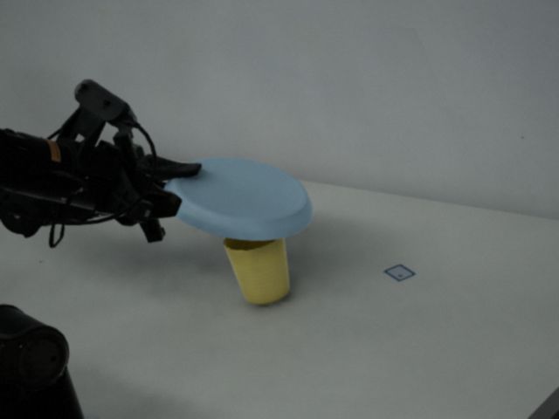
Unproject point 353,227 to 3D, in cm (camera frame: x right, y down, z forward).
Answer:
(10.1, 2.5, 146.2)

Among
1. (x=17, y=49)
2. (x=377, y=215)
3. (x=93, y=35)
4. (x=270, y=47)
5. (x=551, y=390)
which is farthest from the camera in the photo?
(x=17, y=49)

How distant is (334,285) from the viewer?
4.325 feet

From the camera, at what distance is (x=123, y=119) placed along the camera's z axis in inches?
39.59

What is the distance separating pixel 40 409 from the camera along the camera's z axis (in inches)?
40.03

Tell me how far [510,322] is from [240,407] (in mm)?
305

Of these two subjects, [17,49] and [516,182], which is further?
[17,49]

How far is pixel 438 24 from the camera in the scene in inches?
53.02

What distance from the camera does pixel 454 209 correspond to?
144.6cm

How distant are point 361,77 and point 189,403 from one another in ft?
1.824

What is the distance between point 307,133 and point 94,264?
370 millimetres

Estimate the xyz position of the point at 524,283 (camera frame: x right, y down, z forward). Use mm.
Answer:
(281, 85, 1224)

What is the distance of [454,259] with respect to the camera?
4.308 ft

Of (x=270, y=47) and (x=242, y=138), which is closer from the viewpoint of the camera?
(x=270, y=47)

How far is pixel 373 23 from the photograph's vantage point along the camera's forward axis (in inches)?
55.93

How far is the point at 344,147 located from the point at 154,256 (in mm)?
319

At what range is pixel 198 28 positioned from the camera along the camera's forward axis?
5.497 feet

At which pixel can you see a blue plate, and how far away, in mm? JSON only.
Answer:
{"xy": [232, 200], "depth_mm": 1249}
